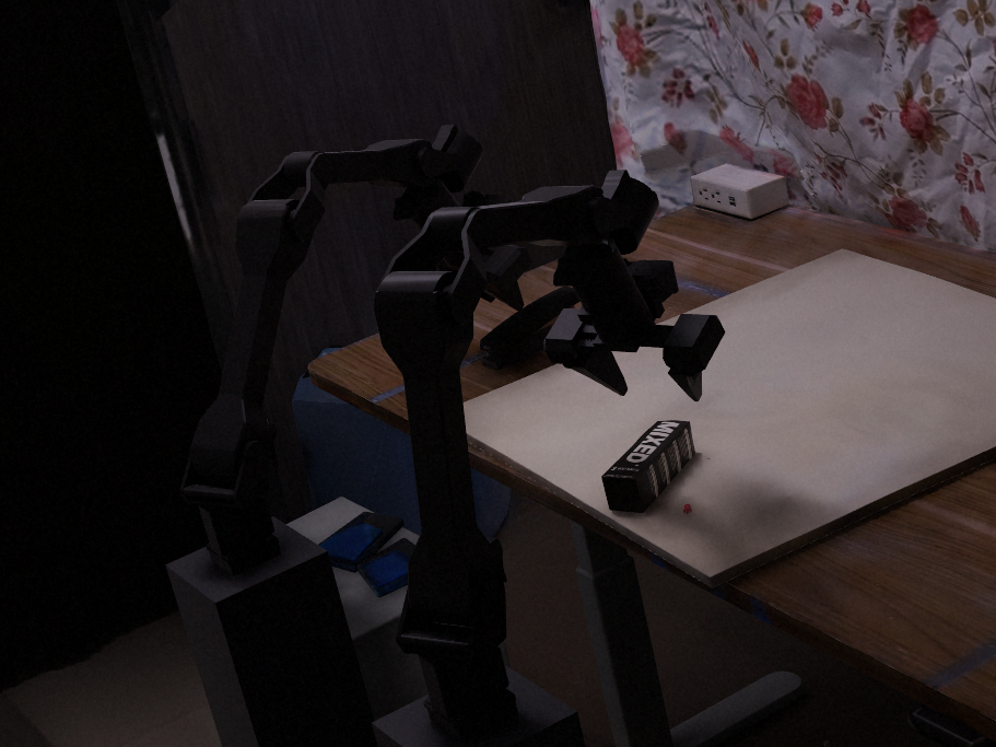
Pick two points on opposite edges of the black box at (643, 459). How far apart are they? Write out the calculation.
Real size ≈ 5.7 cm
Opposite edges: (630, 446), (668, 484)
Size in the image = √((668 - 630)² + (484 - 446)²) = 54 px
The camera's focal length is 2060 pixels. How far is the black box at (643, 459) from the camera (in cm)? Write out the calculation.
Depth = focal length · real size / size in the image = 2060 · 5.7 / 54 = 217.4 cm
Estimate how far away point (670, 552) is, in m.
2.05
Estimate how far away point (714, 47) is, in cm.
296.2
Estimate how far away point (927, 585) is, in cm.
190.3
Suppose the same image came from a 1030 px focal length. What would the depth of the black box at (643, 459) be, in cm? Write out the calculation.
Depth = focal length · real size / size in the image = 1030 · 5.7 / 54 = 108.7 cm
